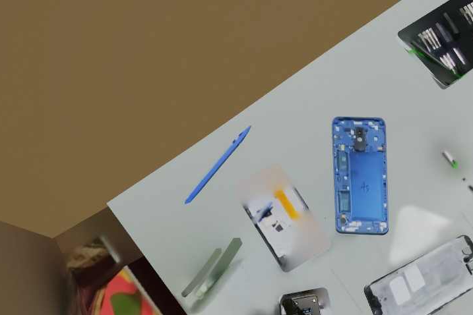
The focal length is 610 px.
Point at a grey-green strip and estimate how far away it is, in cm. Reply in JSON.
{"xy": [218, 270], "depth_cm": 85.7}
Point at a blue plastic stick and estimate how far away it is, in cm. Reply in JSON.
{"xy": [195, 190], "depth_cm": 89.5}
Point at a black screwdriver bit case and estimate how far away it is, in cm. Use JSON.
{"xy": [444, 39], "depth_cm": 90.5}
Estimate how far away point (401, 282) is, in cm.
84.2
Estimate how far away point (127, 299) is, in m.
1.061
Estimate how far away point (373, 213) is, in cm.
86.4
